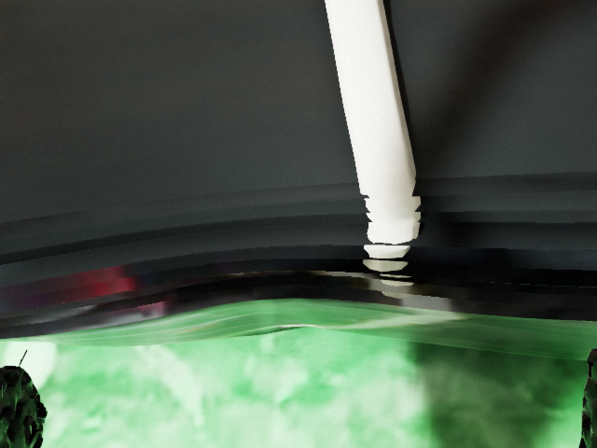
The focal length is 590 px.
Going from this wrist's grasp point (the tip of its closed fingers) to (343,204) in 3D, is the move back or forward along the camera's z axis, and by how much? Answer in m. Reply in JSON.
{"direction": "back", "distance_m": 0.027}

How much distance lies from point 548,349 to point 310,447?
0.060 metres

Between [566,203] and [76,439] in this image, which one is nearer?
[566,203]

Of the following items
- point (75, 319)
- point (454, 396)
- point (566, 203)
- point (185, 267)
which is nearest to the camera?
point (566, 203)

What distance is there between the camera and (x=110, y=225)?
73mm

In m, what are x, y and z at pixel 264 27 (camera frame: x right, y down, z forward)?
(-0.004, -0.023, 0.070)

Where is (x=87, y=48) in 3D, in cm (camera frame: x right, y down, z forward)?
(-2.5, -2.1, 7.0)

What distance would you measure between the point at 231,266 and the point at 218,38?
39 mm

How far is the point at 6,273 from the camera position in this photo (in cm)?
8.0

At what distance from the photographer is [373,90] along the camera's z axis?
0.215 feet

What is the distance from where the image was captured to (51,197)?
2.73 inches

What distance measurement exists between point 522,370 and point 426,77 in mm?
104

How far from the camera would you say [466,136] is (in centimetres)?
6.5

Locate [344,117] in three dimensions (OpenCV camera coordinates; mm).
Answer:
(5, -12, 68)

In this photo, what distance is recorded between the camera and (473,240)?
0.077 m

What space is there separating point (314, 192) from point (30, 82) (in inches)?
1.42

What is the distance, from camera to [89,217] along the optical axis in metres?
0.070

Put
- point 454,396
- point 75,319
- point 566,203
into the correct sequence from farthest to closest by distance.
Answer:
point 454,396
point 75,319
point 566,203

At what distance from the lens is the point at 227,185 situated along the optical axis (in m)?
0.071

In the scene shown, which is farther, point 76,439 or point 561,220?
point 76,439

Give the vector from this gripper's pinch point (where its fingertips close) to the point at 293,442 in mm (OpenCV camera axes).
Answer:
(-3, 26, 45)

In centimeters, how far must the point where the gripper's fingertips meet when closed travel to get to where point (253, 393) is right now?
5.4

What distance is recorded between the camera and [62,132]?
7.0cm

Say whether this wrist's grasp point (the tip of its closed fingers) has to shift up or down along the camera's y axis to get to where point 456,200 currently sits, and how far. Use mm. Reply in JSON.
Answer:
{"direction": "up", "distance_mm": 30}

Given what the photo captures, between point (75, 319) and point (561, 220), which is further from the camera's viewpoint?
point (75, 319)
